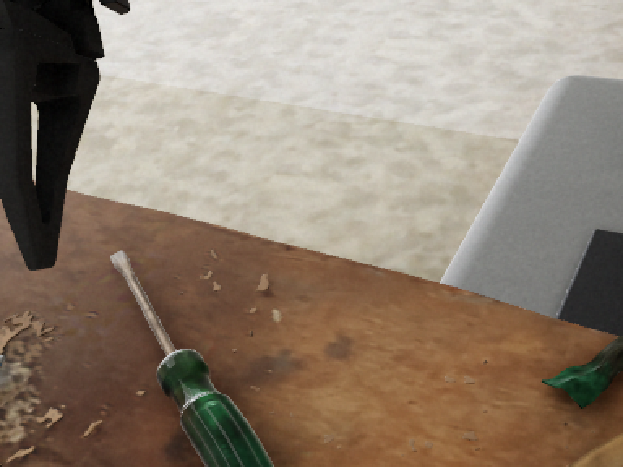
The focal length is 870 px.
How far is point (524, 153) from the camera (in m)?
0.976
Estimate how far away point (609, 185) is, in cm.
91.2
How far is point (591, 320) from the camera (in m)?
0.777
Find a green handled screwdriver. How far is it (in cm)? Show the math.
Location: (195, 402)
Edges: (157, 382), (200, 355)
Size in the image = √((200 - 157)² + (382 - 355)²) = 51 px
Physical size ≈ 2.3 cm
Distance = focal length × physical size / size in the image = 870 × 2.3 / 51 = 39.2 cm
